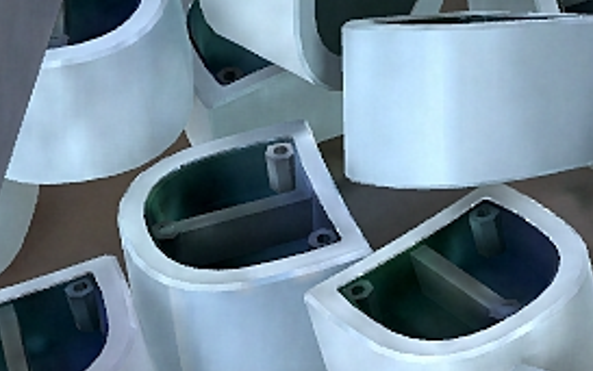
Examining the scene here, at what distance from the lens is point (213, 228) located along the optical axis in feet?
1.846

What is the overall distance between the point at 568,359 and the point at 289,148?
0.262 ft

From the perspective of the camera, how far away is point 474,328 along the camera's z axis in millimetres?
539

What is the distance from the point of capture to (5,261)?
0.607 metres

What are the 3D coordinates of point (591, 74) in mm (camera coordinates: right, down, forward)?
(56, -21, 558)

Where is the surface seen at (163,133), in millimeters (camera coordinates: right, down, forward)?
(-26, -10, 584)

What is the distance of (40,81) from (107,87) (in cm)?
1.3

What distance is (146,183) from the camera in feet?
1.879

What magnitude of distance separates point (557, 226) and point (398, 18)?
6.5 cm

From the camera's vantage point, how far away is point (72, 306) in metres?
0.557

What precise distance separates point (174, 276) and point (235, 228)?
2.1 cm

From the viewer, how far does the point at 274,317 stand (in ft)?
1.808

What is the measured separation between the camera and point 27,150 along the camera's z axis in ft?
1.898

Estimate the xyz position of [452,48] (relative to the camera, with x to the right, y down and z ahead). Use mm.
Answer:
(29, -25, 547)

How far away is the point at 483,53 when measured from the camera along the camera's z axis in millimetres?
547

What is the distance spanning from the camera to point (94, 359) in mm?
537
